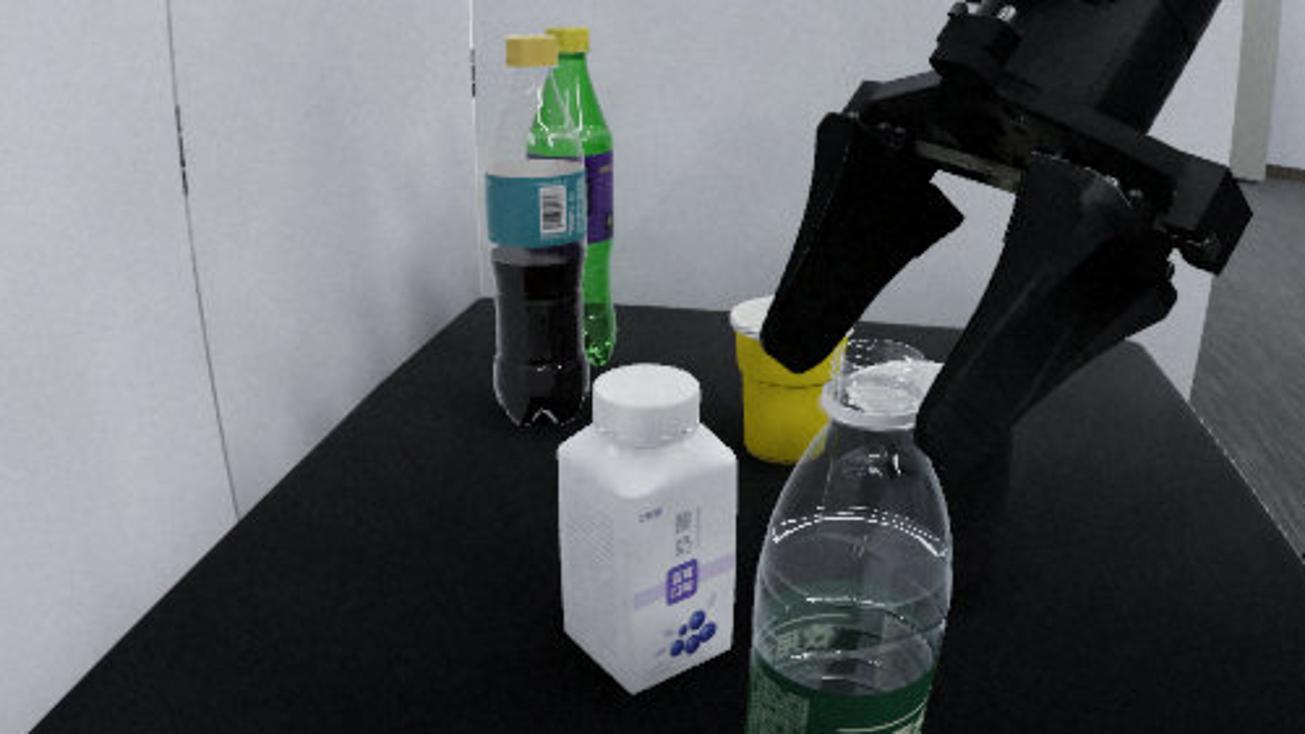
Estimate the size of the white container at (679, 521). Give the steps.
Actual size ≈ 13.3 cm
Edges: (647, 366), (647, 689)
Size in pixels = 689 - 366 = 323 px
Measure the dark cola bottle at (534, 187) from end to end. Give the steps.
Actual size ≈ 23.1 cm
Edges: (528, 34), (544, 412)
Size in pixels = √((544 - 528)² + (412 - 34)²) = 378 px
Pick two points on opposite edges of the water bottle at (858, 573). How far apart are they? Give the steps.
Actual size ≈ 5.7 cm
Edges: (759, 560), (949, 586)
Size in pixels = √((949 - 759)² + (586 - 560)²) = 192 px
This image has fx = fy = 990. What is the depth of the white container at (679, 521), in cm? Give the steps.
Distance from the camera = focal length · actual size / size in pixels = 990 · 13.3 / 323 = 40.8 cm
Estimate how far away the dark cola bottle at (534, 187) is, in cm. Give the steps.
Distance from the camera = focal length · actual size / size in pixels = 990 · 23.1 / 378 = 60.5 cm
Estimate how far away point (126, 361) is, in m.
0.43
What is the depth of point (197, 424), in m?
0.49
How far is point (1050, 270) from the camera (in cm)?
21.0
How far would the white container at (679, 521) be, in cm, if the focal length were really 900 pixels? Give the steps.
Distance from the camera = focal length · actual size / size in pixels = 900 · 13.3 / 323 = 37.1 cm
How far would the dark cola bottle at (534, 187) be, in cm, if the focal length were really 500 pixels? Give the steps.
Distance from the camera = focal length · actual size / size in pixels = 500 · 23.1 / 378 = 30.6 cm
